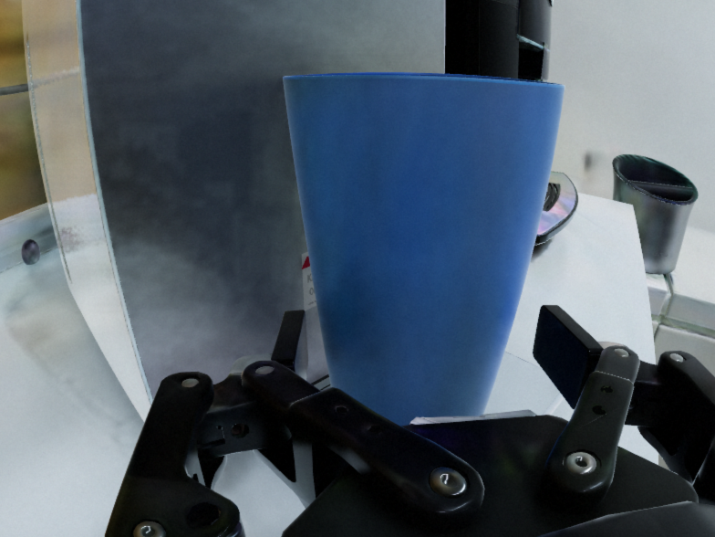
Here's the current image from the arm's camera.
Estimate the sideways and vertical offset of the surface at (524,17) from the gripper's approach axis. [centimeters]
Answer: right 14.1 cm / up 17.9 cm
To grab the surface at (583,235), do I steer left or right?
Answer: right
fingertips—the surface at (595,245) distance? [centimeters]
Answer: ~38.2 cm
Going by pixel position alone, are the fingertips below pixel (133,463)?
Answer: no
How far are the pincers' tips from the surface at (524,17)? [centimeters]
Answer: ~33.8 cm
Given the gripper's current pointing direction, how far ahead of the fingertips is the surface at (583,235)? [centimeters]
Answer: ~30.9 cm
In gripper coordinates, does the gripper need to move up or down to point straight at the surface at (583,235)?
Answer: down
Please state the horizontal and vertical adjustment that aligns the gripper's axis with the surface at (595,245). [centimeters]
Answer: right 25.6 cm / down 4.5 cm
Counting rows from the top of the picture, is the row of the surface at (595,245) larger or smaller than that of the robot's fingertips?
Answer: smaller
